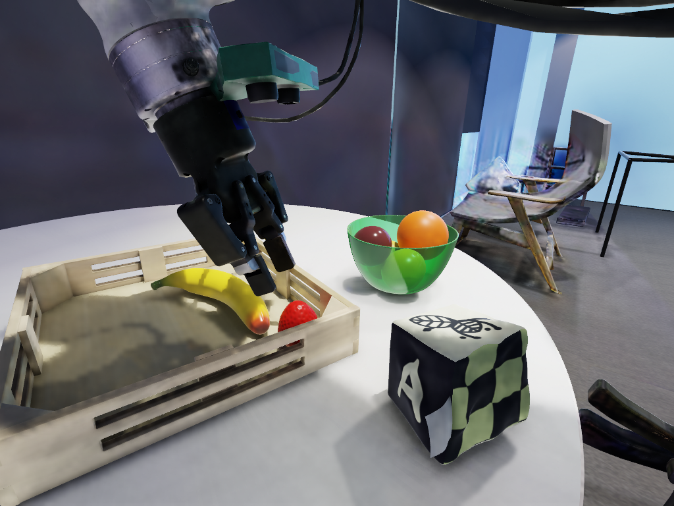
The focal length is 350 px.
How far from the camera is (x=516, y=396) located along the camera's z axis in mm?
260

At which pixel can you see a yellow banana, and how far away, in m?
(232, 292), 0.414 m

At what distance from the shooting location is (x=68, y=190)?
928 millimetres

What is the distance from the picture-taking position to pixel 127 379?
12.64 inches

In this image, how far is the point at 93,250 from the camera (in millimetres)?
626

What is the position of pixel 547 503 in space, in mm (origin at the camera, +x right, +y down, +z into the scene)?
(137, 163, 230)

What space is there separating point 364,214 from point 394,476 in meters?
2.08

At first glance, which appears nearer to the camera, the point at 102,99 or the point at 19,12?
the point at 19,12

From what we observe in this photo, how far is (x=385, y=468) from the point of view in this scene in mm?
251

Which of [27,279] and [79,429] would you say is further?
[27,279]

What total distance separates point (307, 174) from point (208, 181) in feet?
4.80

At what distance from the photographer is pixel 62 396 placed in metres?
0.30

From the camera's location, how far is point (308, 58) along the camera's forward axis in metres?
1.54

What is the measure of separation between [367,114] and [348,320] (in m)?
1.91

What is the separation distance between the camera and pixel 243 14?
1229mm

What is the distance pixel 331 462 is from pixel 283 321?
0.14m

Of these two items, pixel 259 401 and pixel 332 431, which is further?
pixel 259 401

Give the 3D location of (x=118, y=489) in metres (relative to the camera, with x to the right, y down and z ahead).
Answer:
(-0.144, 0.156, 0.233)
